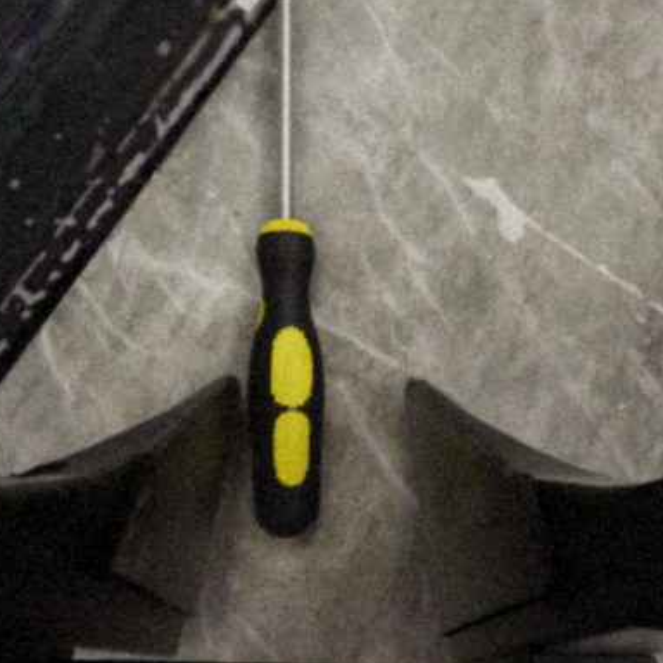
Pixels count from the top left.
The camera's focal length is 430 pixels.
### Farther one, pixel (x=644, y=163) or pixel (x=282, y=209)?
Pixel (x=644, y=163)

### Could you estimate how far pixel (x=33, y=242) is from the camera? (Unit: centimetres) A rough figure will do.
16 centimeters

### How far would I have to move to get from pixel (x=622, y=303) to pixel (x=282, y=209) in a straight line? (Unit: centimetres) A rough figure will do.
14 centimeters

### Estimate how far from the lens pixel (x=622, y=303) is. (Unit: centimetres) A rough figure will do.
17 centimeters

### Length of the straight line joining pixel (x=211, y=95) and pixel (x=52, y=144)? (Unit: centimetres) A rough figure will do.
6 centimeters

